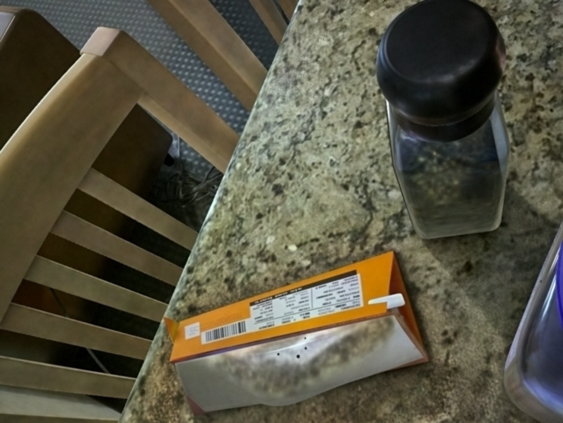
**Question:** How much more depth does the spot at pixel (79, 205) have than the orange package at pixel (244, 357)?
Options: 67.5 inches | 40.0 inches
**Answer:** 40.0 inches

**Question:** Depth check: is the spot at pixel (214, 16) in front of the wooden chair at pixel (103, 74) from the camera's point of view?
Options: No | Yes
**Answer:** No

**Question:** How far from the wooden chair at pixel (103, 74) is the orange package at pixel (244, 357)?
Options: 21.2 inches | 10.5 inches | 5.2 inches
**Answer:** 10.5 inches

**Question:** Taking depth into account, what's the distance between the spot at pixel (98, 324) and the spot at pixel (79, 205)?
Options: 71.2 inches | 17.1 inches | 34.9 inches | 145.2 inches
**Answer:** 17.1 inches

